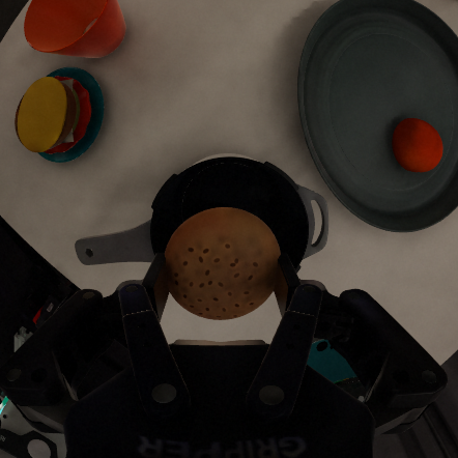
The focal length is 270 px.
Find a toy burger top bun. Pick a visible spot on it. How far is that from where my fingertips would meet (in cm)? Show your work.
Where the fingertips would meet: at (222, 264), depth ≈ 15.5 cm
Toy burger top bun: at (237, 267), depth ≈ 12.9 cm
Forward = object depth - fingertip depth = 12.9 - 15.5 = -2.6 cm
Right of the fingertips ≈ 0.8 cm
Down from the fingertips ≈ -0.2 cm
Distance = sqrt(forward^2 + right^2 + down^2) = sqrt((-2.6)^2 + 0.8^2 + (-0.2)^2) = 2.7 cm
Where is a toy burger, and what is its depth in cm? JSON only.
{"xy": [36, 131], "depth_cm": 18.2}
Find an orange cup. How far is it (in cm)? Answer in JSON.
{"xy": [51, 24], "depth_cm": 14.7}
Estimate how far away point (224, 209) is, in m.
0.135
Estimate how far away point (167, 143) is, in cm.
23.8
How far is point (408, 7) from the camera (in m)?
0.154
